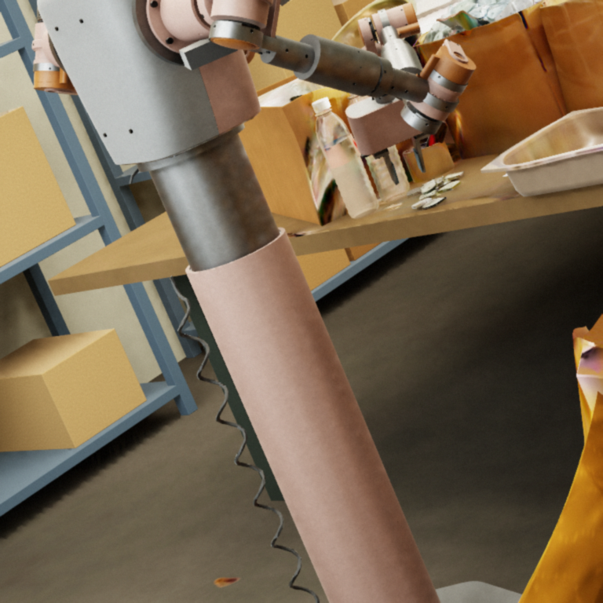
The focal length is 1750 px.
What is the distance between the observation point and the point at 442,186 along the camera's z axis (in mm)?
3195

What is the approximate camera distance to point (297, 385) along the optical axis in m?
2.828

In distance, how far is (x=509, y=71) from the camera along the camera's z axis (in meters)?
3.165

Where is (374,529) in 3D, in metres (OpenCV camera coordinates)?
(0.120, 0.378, 2.897)

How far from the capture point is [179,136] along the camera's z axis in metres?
2.674

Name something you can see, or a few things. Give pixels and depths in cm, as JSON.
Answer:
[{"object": "clear plastic bottle", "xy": [357, 187], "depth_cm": 321.3}, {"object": "rectangular tray", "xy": [564, 148], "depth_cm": 298.4}]

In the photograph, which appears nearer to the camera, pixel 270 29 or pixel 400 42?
pixel 270 29

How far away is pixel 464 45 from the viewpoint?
318.6 cm

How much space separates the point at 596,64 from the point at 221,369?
141.6cm

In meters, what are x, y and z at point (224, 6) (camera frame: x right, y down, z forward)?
(-0.106, -0.403, 2.394)

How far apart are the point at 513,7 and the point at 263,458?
142.5 centimetres

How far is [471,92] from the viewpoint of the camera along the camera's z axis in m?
3.243

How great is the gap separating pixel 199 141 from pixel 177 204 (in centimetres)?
13.4

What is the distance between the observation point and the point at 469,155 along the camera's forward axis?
3353 millimetres

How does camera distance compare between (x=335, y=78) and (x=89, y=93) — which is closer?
(x=335, y=78)

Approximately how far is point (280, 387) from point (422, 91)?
54.7cm

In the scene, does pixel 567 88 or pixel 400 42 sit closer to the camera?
pixel 400 42

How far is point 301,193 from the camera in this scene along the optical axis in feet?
11.049
